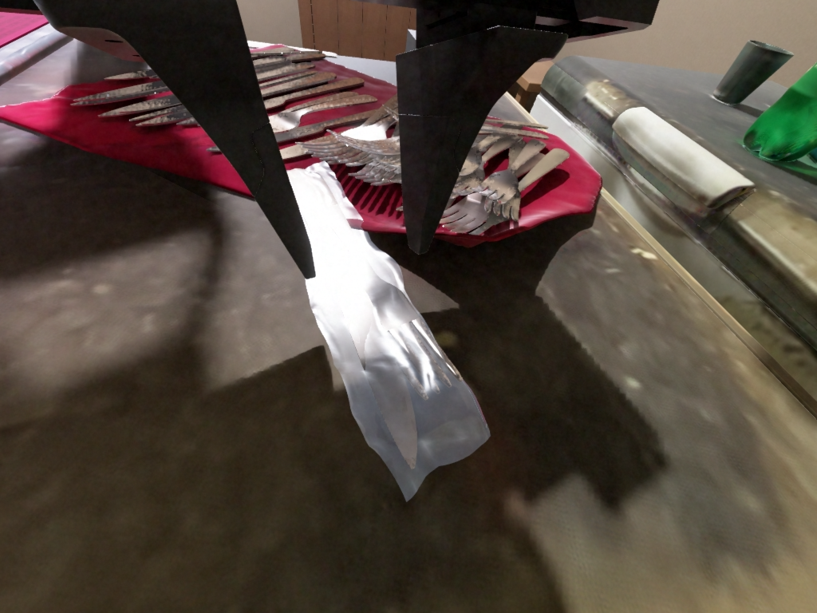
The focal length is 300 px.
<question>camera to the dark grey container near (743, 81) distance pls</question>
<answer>46.7 centimeters.</answer>
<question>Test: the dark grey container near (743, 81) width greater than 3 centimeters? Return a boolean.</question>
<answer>True</answer>
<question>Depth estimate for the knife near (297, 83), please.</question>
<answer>27.2 centimeters.</answer>
